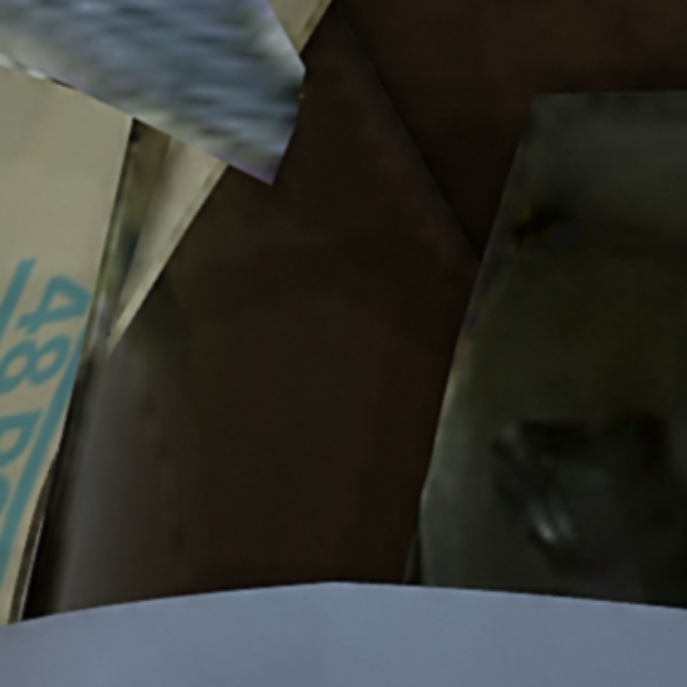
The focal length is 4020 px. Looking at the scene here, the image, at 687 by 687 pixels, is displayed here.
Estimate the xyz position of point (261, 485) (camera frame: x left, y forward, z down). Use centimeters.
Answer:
(3.0, 148.3, 5.2)

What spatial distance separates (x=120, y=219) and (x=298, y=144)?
17.2 cm

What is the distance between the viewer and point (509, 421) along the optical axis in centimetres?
142.9

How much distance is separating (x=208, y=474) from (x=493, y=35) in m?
0.244

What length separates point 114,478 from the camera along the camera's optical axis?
4.471ft

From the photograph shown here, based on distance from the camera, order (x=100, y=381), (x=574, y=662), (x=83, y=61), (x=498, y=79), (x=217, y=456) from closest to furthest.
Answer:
(x=574, y=662) → (x=83, y=61) → (x=100, y=381) → (x=217, y=456) → (x=498, y=79)

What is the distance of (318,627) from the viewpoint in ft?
2.919

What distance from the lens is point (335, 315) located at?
1.564 meters

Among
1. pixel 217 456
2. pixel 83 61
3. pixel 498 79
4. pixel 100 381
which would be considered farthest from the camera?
pixel 498 79

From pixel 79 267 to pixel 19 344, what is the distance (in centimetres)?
3.5

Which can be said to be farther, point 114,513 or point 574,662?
point 114,513

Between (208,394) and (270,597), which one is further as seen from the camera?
(208,394)

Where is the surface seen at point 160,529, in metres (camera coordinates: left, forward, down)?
(0.063, 1.395, 0.065)

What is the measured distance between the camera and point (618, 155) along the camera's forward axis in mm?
1480

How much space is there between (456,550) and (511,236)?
0.439ft

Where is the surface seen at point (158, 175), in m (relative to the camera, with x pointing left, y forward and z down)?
(0.065, 1.414, -0.059)

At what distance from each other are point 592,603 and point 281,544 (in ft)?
2.067

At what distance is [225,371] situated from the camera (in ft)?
4.783

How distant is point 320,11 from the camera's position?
143.0 cm

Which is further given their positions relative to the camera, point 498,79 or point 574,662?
point 498,79

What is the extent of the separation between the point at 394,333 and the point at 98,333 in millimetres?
285

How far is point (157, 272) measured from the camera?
137.9 cm

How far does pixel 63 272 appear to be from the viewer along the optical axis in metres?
1.408
